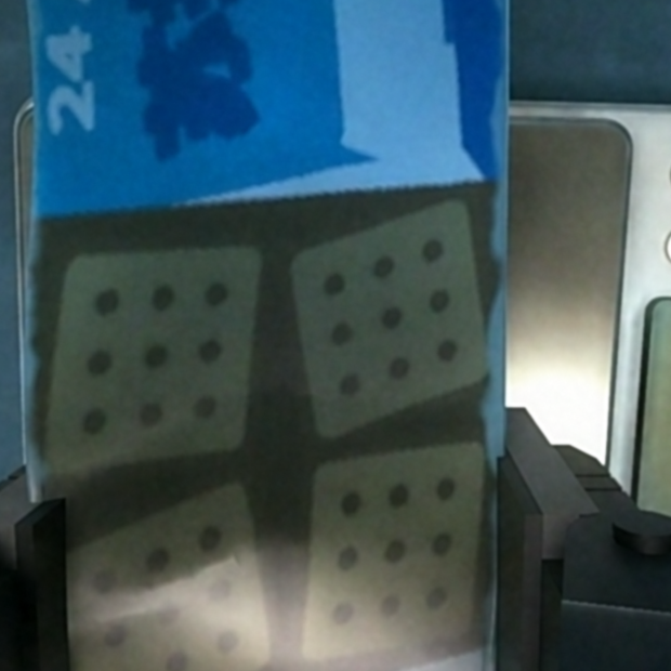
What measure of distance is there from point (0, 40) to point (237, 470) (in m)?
0.104

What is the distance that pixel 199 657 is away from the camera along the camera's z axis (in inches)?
3.53

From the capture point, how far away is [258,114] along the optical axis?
8.4cm

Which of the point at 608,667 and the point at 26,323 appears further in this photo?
the point at 26,323

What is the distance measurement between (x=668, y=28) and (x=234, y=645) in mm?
125

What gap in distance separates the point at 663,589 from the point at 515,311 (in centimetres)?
8.6

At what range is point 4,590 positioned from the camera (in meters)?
0.077

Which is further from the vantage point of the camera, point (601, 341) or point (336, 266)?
point (601, 341)

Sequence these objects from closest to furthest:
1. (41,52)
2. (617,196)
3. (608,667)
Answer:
(608,667) < (41,52) < (617,196)

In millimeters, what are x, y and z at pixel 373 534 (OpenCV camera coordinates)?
(4, 20, 92)

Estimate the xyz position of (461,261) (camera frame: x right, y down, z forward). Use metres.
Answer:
(0.013, -0.007, 0.090)

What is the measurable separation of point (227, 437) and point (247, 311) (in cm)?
1.2

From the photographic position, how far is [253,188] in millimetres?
85

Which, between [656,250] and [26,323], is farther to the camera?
[656,250]

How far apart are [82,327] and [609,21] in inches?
4.49

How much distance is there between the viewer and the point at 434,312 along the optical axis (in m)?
0.091

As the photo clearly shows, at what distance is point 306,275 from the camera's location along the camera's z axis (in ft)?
0.288

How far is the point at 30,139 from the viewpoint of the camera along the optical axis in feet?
0.464

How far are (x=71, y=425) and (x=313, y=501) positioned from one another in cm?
2.4

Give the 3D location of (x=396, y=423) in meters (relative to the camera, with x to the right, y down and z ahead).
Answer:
(0.006, 0.009, 0.092)

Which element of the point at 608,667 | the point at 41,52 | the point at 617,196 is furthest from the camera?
the point at 617,196

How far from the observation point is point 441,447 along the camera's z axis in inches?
3.67

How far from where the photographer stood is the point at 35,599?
3.11 inches
